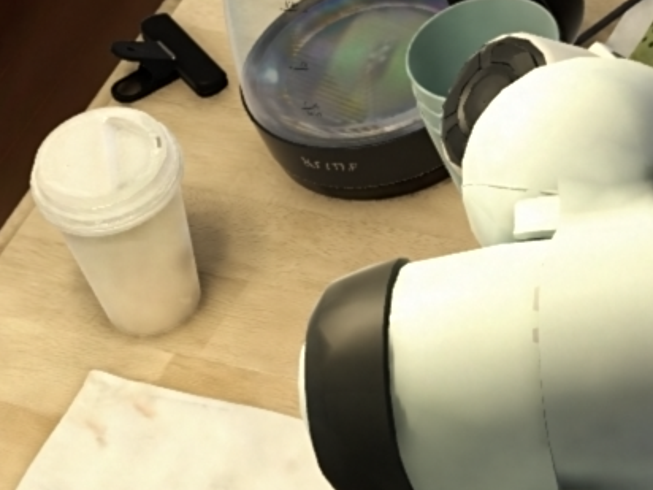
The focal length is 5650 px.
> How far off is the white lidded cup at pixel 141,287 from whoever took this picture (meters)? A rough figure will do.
That's 3.3 meters.
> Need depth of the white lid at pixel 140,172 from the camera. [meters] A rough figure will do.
3.3 meters, roughly.
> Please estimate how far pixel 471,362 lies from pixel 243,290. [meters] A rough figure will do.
That's roughly 1.1 meters.
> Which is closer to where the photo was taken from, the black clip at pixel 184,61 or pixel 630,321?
Closer: pixel 630,321
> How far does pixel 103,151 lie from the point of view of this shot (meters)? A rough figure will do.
It's roughly 3.3 meters from the lens.
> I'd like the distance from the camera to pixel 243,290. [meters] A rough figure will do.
Maybe 3.4 meters.
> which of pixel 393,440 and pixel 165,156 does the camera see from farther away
Pixel 165,156 is the more distant one.
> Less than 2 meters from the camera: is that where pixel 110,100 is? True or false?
false
